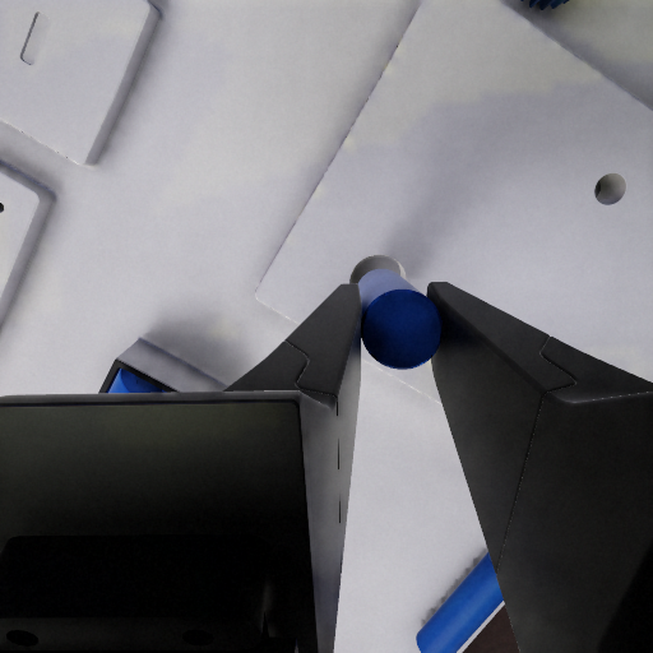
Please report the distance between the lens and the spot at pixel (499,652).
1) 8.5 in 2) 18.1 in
1
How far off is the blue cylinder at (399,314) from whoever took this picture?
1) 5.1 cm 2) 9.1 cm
2
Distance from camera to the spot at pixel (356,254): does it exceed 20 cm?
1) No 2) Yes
1
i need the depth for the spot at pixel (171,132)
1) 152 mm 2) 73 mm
1
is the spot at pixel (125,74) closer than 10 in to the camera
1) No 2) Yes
2
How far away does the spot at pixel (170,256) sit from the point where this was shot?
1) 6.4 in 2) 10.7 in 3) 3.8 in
1
